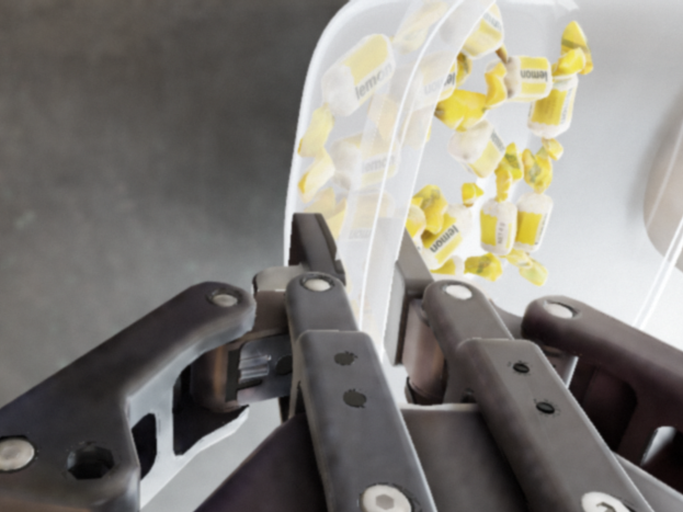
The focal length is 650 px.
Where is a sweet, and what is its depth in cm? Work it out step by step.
Pixel: (538, 179)
Opposite edges: (529, 281), (536, 153)
Apparent span = sqrt((536 - 529)^2 + (281 - 153)^2) = 128 px
True span: about 5.0 cm
Distance = focal length * true span / apparent span = 650 * 5.0 / 128 = 25.4 cm
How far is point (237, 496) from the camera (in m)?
0.08
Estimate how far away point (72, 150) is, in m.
0.17
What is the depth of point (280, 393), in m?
0.12
